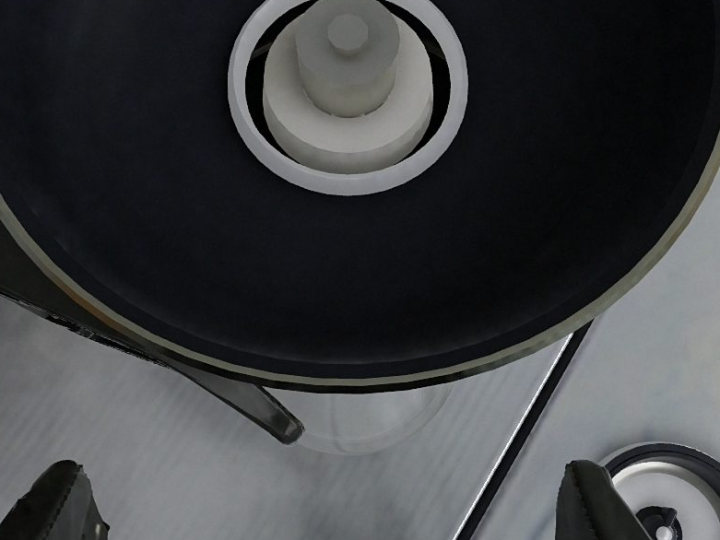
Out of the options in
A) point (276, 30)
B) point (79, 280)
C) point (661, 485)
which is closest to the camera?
point (79, 280)

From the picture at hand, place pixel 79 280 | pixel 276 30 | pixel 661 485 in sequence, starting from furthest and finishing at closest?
pixel 661 485 > pixel 276 30 > pixel 79 280

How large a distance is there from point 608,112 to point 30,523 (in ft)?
0.272

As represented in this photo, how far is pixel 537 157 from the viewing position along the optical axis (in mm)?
72

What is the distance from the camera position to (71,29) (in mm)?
71

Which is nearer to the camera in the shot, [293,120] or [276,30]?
[293,120]

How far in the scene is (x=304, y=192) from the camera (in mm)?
72

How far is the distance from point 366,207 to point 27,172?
0.029 meters

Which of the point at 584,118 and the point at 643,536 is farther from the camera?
the point at 643,536

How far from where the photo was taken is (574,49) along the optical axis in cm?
7.4

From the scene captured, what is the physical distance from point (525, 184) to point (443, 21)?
1.8 cm

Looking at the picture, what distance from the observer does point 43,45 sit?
0.068 m

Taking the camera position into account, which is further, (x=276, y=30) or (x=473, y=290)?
(x=276, y=30)

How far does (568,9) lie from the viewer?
0.245 ft

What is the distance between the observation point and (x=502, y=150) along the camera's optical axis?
0.073 meters

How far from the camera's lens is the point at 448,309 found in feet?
0.214

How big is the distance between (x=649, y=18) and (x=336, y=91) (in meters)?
0.029

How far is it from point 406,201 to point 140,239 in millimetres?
24

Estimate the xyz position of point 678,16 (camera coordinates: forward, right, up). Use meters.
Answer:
(0.066, 0.027, 0.022)

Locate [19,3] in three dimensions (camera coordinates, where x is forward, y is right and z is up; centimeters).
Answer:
(6.6, -2.9, 2.3)

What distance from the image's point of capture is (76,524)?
0.106 m

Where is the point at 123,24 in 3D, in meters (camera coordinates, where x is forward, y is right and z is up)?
(0.074, -0.023, 0.023)
